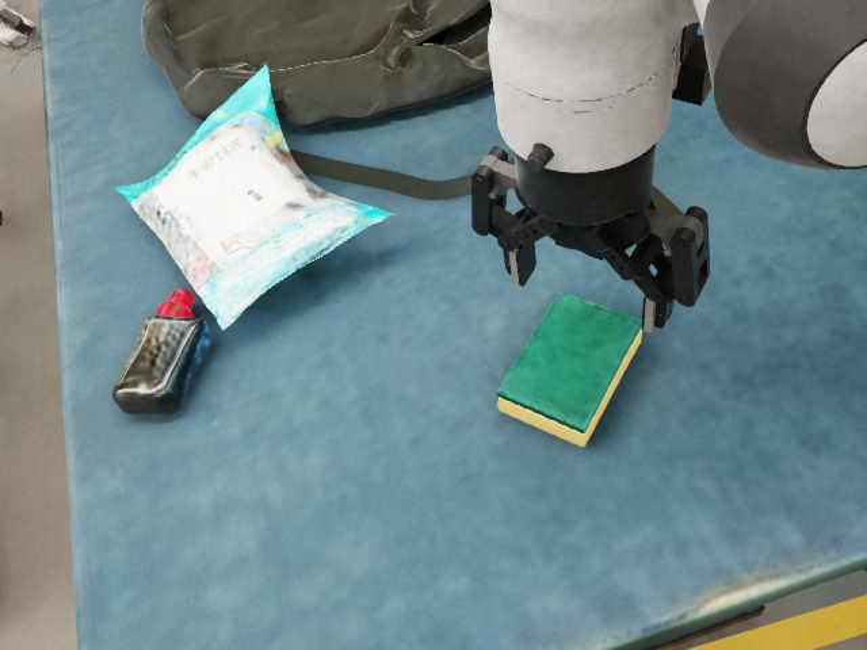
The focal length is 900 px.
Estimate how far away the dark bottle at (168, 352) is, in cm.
66.9
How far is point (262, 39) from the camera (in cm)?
89.9
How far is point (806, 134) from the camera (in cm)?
31.4
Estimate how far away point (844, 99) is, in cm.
29.8
